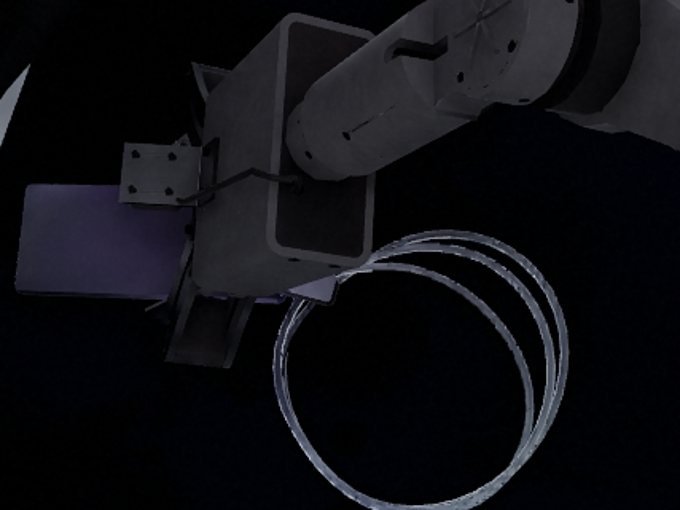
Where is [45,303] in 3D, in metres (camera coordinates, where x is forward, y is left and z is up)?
(0.657, 0.164, -0.027)

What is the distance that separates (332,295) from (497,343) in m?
0.092

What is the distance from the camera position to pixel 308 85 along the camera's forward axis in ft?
1.503

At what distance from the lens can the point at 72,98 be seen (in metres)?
0.684

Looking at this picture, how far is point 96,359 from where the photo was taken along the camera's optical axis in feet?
2.122

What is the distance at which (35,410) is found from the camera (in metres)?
0.644

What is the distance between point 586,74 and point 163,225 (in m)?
0.357

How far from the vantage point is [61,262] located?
0.649 m

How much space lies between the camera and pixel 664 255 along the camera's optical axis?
628mm

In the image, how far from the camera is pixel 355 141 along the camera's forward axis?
405 mm

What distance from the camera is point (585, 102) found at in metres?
0.345

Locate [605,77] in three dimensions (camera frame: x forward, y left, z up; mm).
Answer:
(338, -76, 51)

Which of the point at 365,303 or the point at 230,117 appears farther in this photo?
the point at 365,303

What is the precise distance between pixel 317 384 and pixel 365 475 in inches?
2.14

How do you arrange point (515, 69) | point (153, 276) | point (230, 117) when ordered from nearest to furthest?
point (515, 69) → point (230, 117) → point (153, 276)

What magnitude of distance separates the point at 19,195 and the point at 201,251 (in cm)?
20.5

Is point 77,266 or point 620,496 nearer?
point 620,496

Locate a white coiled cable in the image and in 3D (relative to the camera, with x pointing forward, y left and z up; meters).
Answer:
[325, 287], at (0.626, 0.008, -0.017)
